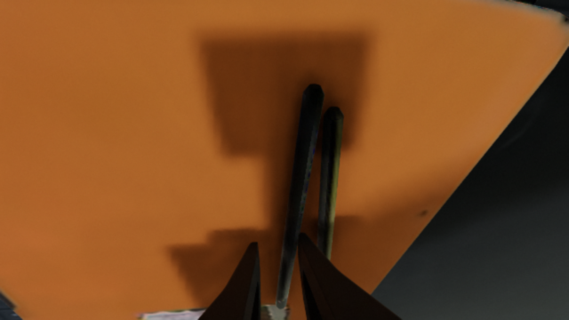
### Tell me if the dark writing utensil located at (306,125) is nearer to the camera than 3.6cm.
No

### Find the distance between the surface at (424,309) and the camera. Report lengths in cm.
About 34.5cm

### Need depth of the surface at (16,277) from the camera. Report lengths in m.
About 0.113m

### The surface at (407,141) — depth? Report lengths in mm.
About 86mm

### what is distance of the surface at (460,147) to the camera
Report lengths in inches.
About 3.5in

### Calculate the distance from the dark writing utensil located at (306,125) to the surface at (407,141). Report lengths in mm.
About 38mm

